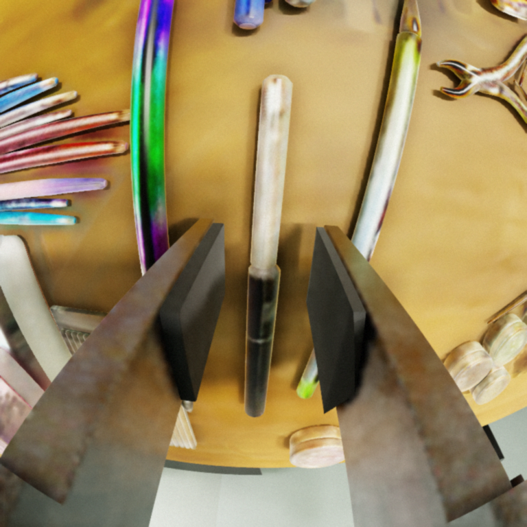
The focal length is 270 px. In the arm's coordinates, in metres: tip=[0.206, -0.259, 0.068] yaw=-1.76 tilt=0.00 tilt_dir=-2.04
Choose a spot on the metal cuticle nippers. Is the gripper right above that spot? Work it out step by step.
Metal cuticle nippers: at (475, 79)
Spot straight below the gripper: (267, 253)
Error right in the image ≈ 0.066 m
Error up in the image ≈ 0.069 m
Image right, in the arm's axes = (cos(yaw), sin(yaw)) = (cos(-1.76), sin(-1.76)) = (-0.188, -0.982)
Image up, in the arm's axes = (-sin(yaw), cos(yaw)) = (0.982, -0.188)
Move = error right × image right + error up × image up = 0.066 × (-0.188, -0.982) + 0.069 × (0.982, -0.188) = (0.055, -0.078) m
Target = tip + move = (0.206, -0.259) + (0.055, -0.078) = (0.261, -0.337) m
Length of the move = √(0.055² + (-0.078)²) = 0.095 m
Lined up (within 0.02 m)? 0.095 ≥ 0.02, so no
